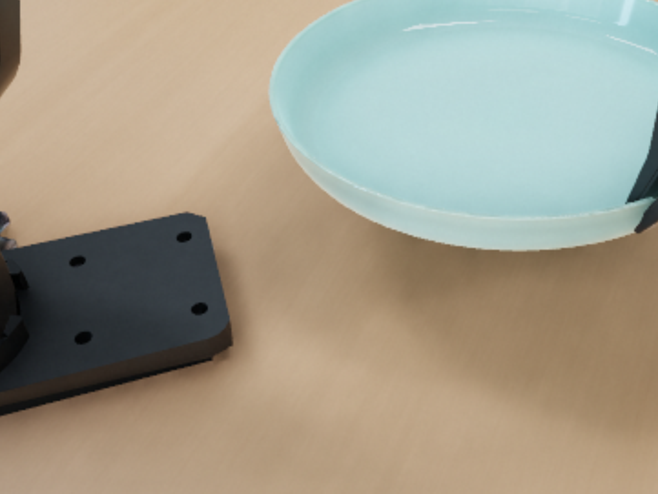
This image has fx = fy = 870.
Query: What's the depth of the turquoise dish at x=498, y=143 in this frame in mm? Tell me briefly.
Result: 323 mm, roughly.
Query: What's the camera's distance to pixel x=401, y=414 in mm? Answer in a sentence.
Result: Pixel x=401, y=414 sits about 297 mm away.
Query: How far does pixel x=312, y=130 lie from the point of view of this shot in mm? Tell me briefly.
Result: About 340 mm.
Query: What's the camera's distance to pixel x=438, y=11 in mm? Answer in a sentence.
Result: Pixel x=438, y=11 sits about 398 mm away.
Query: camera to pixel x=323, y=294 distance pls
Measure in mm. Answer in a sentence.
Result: That's 340 mm.
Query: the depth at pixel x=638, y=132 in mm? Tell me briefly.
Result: Depth: 321 mm.
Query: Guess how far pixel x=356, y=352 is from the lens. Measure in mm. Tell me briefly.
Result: Somewhere near 318 mm.
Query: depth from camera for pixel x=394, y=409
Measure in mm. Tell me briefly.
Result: Approximately 299 mm.
